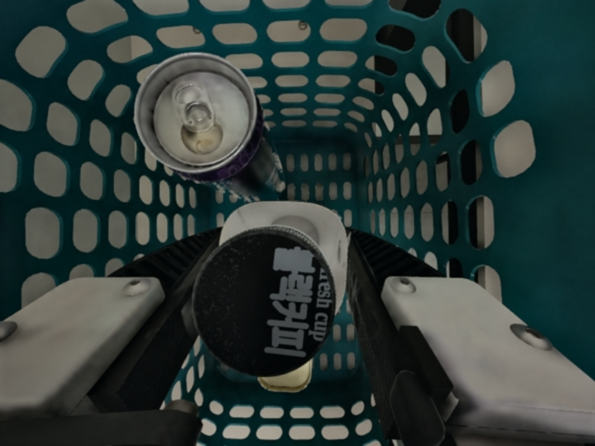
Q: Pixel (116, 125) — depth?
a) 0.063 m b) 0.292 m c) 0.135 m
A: c
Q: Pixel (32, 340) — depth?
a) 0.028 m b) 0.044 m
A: b
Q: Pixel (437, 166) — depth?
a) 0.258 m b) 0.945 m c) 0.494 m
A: b
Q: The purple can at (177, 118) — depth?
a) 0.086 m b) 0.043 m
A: a
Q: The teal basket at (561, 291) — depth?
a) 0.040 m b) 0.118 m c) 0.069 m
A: c
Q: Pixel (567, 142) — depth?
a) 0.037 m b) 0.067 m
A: b
